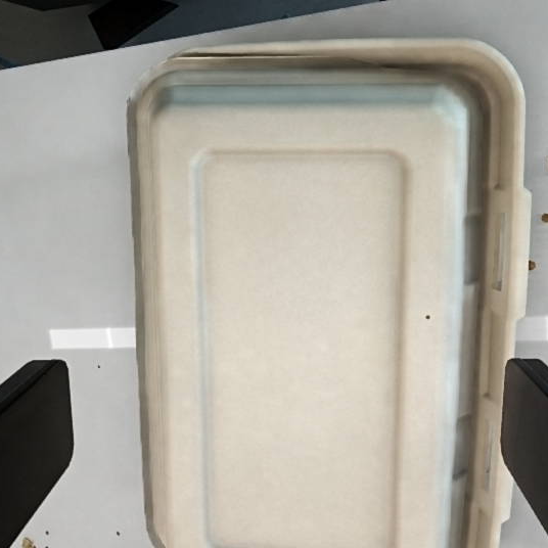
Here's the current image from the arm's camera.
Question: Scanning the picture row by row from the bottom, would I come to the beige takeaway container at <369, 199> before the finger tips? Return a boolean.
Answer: false

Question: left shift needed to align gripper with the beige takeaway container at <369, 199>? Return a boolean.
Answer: false

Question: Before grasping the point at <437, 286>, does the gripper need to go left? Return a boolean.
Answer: false

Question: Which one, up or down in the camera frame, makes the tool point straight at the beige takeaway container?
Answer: up

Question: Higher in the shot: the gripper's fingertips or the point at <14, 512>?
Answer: the gripper's fingertips

